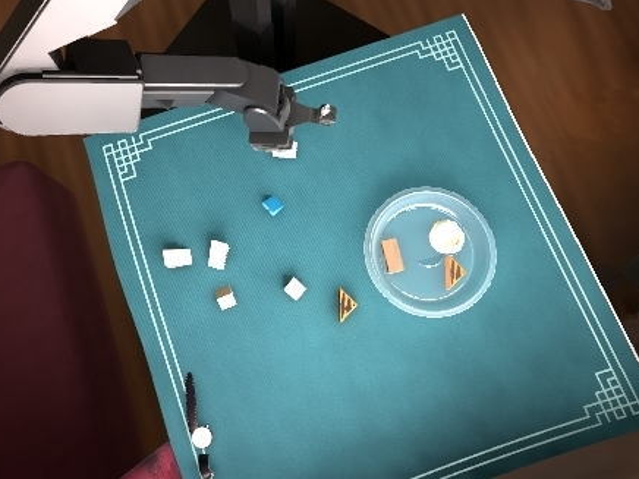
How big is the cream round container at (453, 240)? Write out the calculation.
Physical size ≈ 6.0 cm
Edges: (429, 236), (464, 236)
Size in pixels = 464 - 429 = 35 px
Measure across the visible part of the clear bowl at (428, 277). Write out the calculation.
Physical size ≈ 23.1 cm
Edges: (400, 192), (460, 311)
Size in pixels = sqrt((460 - 400)^2 + (311 - 192)^2) = 133 px
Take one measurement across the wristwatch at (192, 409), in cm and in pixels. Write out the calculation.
Physical size ≈ 10.8 cm
Edges: (184, 384), (205, 448)
Size in pixels = sqrt((205 - 184)^2 + (448 - 384)^2) = 67 px
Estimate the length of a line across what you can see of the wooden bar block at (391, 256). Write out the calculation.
Physical size ≈ 6.1 cm
Edges: (387, 239), (396, 272)
Size in pixels = sqrt((396 - 387)^2 + (272 - 239)^2) = 34 px
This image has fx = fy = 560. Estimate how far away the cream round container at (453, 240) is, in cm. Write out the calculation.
Distance from the camera = focal length * physical size / size in pixels = 560 * 6.0 / 35 = 96.0 cm
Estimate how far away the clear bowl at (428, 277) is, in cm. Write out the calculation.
Distance from the camera = focal length * physical size / size in pixels = 560 * 23.1 / 133 = 97.3 cm
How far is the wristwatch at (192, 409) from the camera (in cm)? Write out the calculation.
Distance from the camera = focal length * physical size / size in pixels = 560 * 10.8 / 67 = 90.3 cm
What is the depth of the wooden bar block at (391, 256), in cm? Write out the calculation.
Distance from the camera = focal length * physical size / size in pixels = 560 * 6.1 / 34 = 100.5 cm
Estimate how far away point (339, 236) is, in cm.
102.6
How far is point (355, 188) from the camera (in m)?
1.050
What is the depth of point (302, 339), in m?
0.980
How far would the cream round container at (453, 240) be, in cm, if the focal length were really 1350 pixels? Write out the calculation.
Distance from the camera = focal length * physical size / size in pixels = 1350 * 6.0 / 35 = 231.4 cm
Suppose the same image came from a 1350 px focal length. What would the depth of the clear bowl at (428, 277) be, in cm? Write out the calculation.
Distance from the camera = focal length * physical size / size in pixels = 1350 * 23.1 / 133 = 234.5 cm
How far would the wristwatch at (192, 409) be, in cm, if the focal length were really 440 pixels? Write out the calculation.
Distance from the camera = focal length * physical size / size in pixels = 440 * 10.8 / 67 = 70.9 cm
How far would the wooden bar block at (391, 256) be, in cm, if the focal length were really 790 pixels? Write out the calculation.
Distance from the camera = focal length * physical size / size in pixels = 790 * 6.1 / 34 = 141.7 cm
